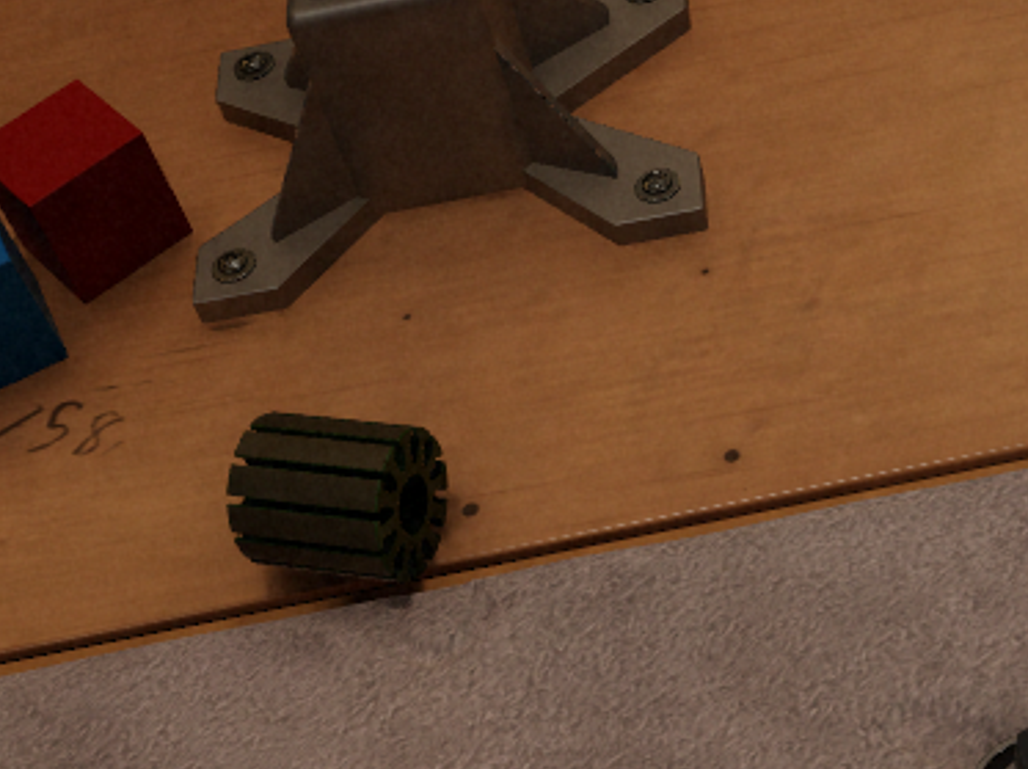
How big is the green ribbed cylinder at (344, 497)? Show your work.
True span ≈ 5.6 cm
Opposite edges: (228, 485), (446, 508)
Span in pixels = sqrt((446 - 228)^2 + (508 - 485)^2) = 219 px
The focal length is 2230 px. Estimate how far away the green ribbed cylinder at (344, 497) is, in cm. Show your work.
Distance = focal length * true span / span in pixels = 2230 * 5.6 / 219 = 57.0 cm
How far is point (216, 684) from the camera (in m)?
0.564
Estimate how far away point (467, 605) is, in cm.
56.6
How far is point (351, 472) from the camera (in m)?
0.559
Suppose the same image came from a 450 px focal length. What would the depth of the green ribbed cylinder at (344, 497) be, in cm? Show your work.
Distance = focal length * true span / span in pixels = 450 * 5.6 / 219 = 11.5 cm
